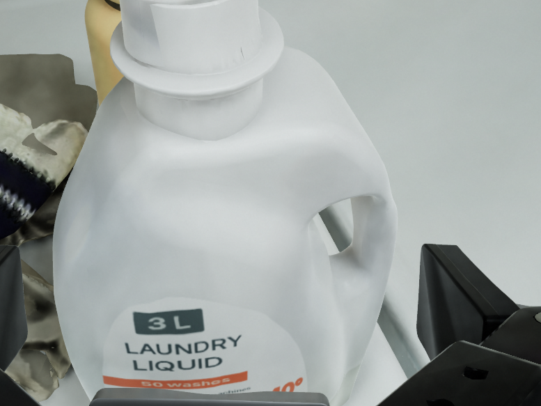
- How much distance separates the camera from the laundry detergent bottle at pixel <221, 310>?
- Approximately 31.9 cm.
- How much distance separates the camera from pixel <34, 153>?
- Approximately 50.7 cm.
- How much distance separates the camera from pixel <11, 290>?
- Approximately 13.9 cm.
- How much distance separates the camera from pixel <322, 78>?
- Approximately 31.8 cm.
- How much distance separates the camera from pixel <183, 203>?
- Approximately 28.4 cm.
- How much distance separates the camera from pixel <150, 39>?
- Approximately 24.9 cm.
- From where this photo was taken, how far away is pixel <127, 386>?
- Its depth is about 35.7 cm.
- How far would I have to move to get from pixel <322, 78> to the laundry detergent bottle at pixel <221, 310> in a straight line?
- Around 11.6 cm, point to point.
